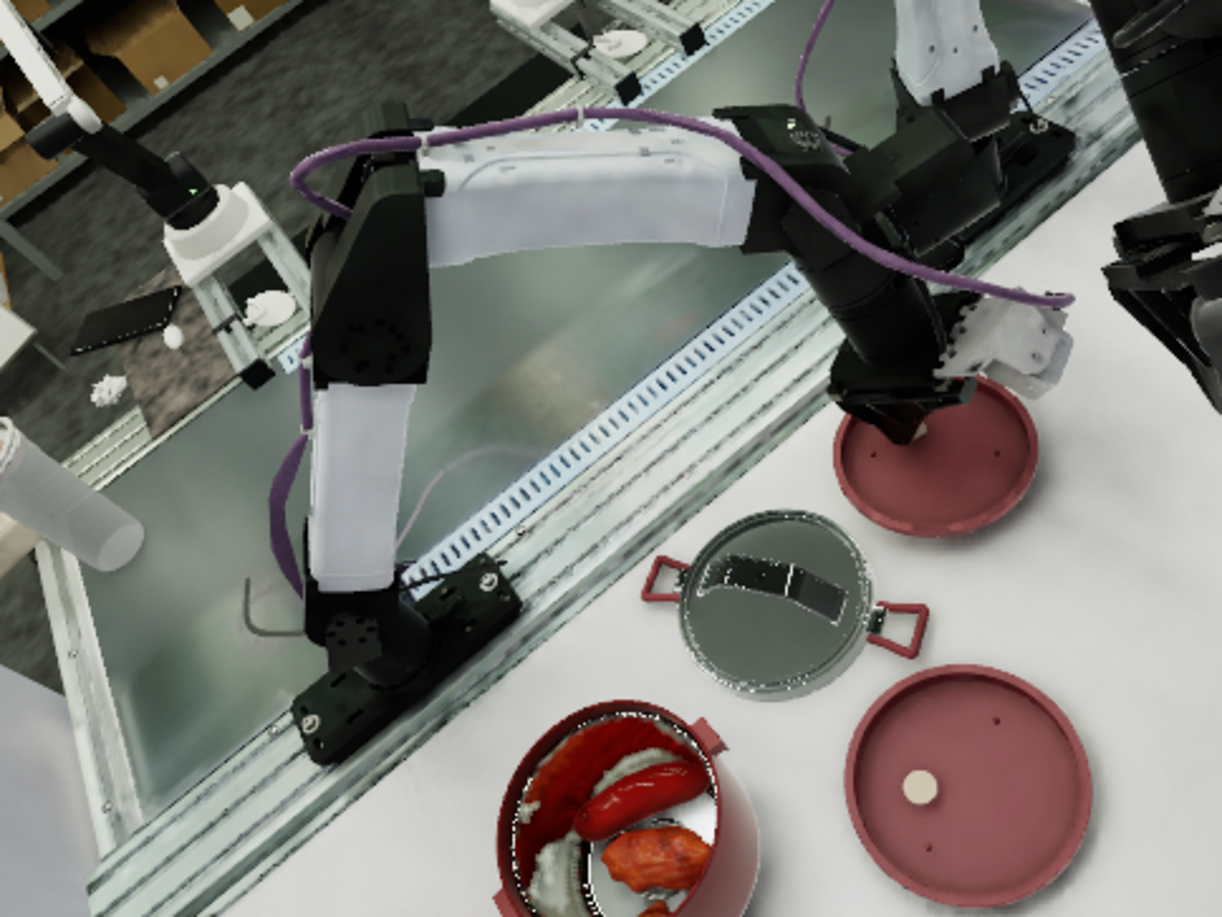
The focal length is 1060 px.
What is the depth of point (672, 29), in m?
1.223
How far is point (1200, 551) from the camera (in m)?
0.686
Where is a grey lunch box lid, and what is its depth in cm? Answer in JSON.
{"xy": [761, 607], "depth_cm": 75.6}
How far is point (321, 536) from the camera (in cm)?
69.3
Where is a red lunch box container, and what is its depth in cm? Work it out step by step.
Pixel: (541, 893)
Endpoints: (502, 799), (757, 872)
Size in pixels = sqrt((757 - 502)**2 + (872 - 799)**2) = 265 px
Real size ~ 16.2 cm
Depth = focal length * real size / size in pixels = 1060 * 16.2 / 265 = 64.8 cm
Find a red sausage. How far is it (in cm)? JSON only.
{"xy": [662, 784], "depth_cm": 69.1}
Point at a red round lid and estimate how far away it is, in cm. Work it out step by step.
Pixel: (932, 756)
Endpoints: (843, 786), (1092, 786)
Size in pixels = 1092 - 843 = 249 px
Real size ~ 14.6 cm
Depth = focal length * real size / size in pixels = 1060 * 14.6 / 249 = 62.2 cm
